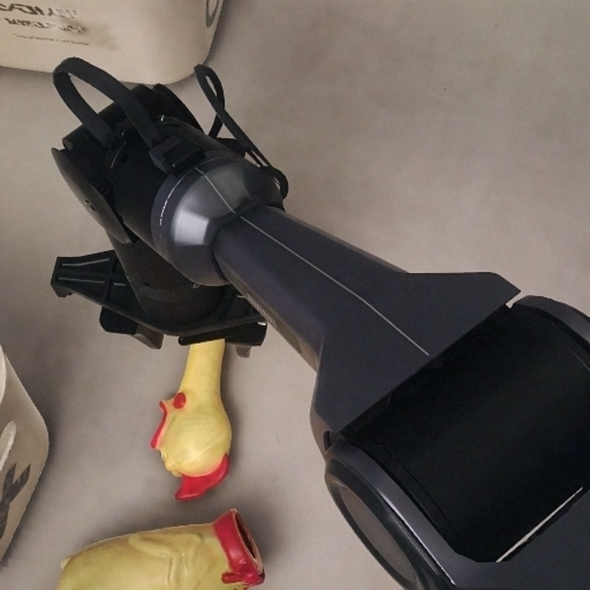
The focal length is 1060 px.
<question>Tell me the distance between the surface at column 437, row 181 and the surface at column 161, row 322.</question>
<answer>Roughly 299 mm.</answer>
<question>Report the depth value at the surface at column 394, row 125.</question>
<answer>Roughly 868 mm.</answer>
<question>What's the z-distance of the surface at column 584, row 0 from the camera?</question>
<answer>Roughly 912 mm.</answer>
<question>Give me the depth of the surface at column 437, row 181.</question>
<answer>Roughly 843 mm.</answer>
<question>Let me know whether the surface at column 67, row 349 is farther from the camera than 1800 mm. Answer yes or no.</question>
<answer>No.</answer>
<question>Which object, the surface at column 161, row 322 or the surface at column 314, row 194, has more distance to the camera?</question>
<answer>The surface at column 314, row 194.</answer>
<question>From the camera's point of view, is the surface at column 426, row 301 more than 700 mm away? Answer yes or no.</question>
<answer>No.</answer>
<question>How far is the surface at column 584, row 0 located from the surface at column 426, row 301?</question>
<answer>Roughly 642 mm.</answer>
